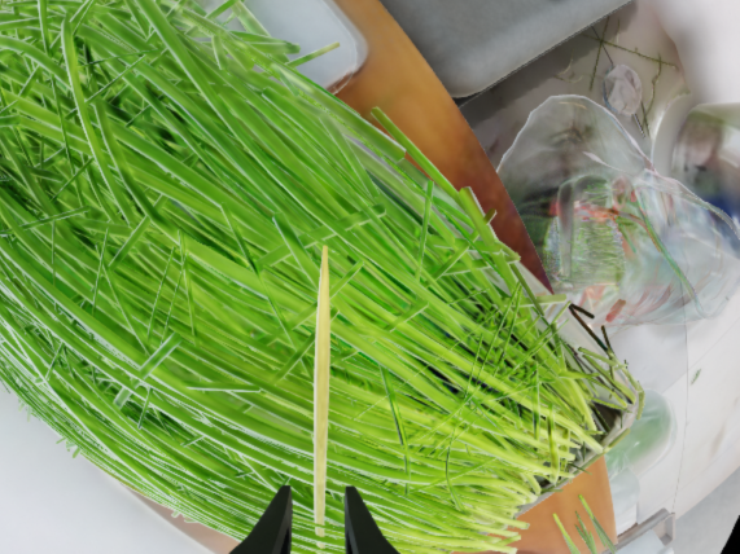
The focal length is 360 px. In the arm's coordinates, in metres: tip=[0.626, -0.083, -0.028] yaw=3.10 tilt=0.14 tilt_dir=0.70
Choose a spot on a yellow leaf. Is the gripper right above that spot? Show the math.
Yellow leaf: pixel (319, 462)
Going straight down, the gripper lands at: (321, 473)
Error right in the picture ~ -0.001 m
Error up in the picture ~ 0.007 m
Picture right, in the arm's axes = (cos(yaw), sin(yaw)) = (cos(3.10), sin(3.10)) = (-0.999, 0.042)
Picture up, in the arm's axes = (-sin(yaw), cos(yaw)) = (-0.042, -0.999)
Move = error right * picture right + error up * picture up = -0.001 * (-0.999, 0.042) + 0.007 * (-0.042, -0.999) = (0.001, -0.007) m
Goal = tip + move = (0.626, -0.083) + (0.001, -0.007) = (0.627, -0.090) m
Length of the move = sqrt(0.001**2 + (-0.007)**2) = 0.007 m
Lined up (within 0.02 m)? 0.007 < 0.02, so yes
